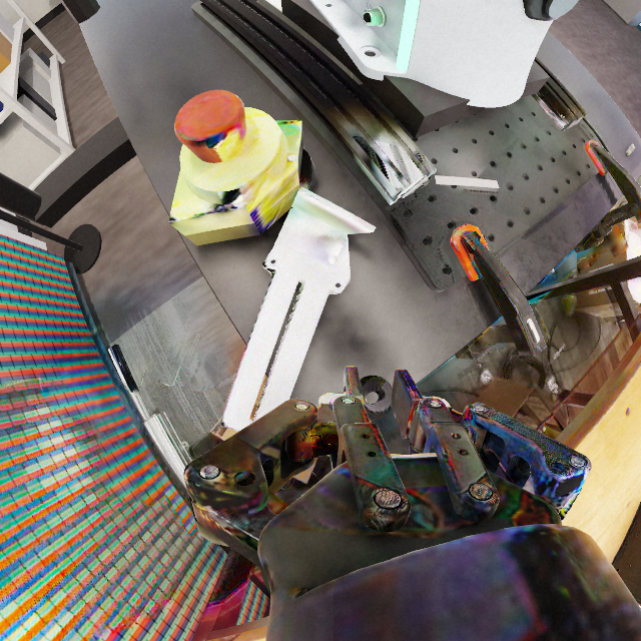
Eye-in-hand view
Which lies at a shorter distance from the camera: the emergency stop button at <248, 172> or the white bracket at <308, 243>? emergency stop button
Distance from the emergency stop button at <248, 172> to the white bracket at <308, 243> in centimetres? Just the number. 7.4
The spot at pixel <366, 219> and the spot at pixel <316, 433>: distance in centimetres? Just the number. 17.3
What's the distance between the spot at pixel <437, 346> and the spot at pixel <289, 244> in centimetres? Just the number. 13.2
